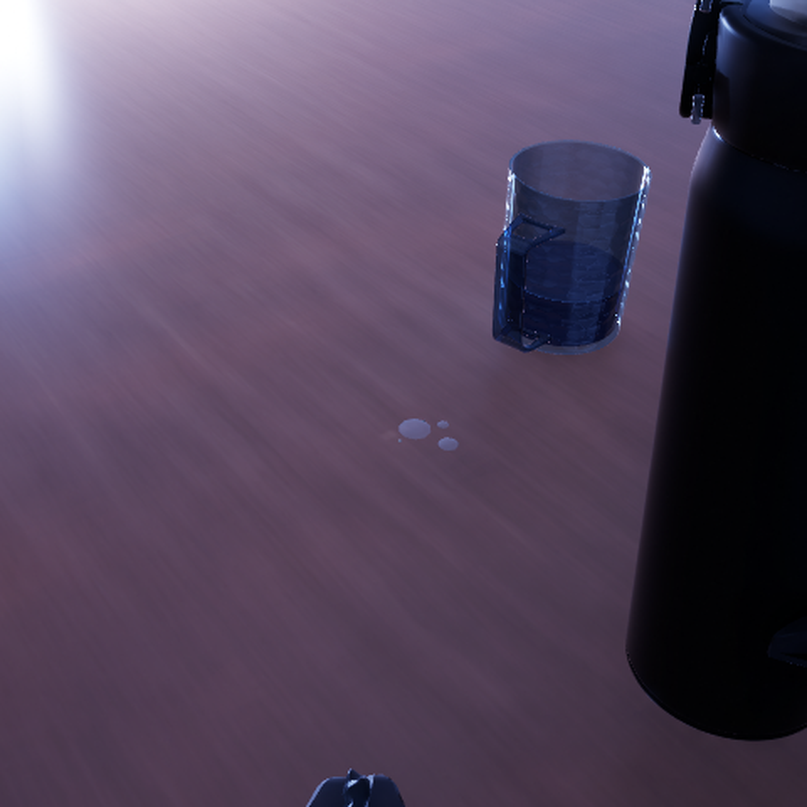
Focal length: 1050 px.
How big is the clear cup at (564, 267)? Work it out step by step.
Actual size ≈ 12.1 cm
Opposite edges: (552, 352), (584, 141)
Size in the image = √((584 − 552)² + (352 − 141)²) = 213 px
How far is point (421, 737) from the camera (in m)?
0.397
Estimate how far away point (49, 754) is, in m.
0.389
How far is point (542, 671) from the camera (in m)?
0.423
